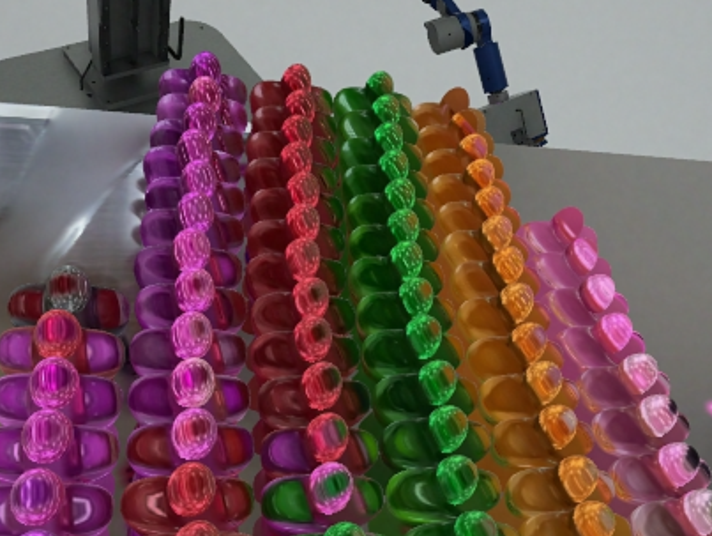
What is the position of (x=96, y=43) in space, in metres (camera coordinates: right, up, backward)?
(-0.484, 0.419, -1.398)

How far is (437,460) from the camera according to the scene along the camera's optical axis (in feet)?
1.619

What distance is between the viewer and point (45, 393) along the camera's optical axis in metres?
0.432

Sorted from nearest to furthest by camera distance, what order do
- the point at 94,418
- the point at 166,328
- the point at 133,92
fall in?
1. the point at 94,418
2. the point at 166,328
3. the point at 133,92

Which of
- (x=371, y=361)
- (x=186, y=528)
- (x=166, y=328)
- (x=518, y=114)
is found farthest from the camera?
(x=518, y=114)

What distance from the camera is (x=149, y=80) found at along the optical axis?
151.5 centimetres

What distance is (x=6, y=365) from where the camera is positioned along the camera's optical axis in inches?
18.35

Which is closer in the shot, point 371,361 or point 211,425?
point 211,425

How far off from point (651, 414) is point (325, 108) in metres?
0.369

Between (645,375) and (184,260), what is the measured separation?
0.335 metres

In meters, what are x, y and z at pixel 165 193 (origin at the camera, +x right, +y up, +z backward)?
(-0.141, 0.055, -0.558)

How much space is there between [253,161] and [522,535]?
1.109ft

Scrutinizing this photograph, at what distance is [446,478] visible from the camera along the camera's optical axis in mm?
455

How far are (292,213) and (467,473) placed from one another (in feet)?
0.724

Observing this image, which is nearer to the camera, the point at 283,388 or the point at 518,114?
the point at 283,388

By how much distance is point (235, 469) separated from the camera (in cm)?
46.6

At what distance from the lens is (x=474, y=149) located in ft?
2.100

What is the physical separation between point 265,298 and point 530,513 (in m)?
0.228

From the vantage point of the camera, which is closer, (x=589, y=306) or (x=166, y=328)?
(x=166, y=328)

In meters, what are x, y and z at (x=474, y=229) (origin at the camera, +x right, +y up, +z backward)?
(0.099, 0.033, -0.623)

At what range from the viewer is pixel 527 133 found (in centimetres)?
128.5

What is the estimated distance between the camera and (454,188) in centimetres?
63.4

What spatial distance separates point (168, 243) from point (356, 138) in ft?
0.616
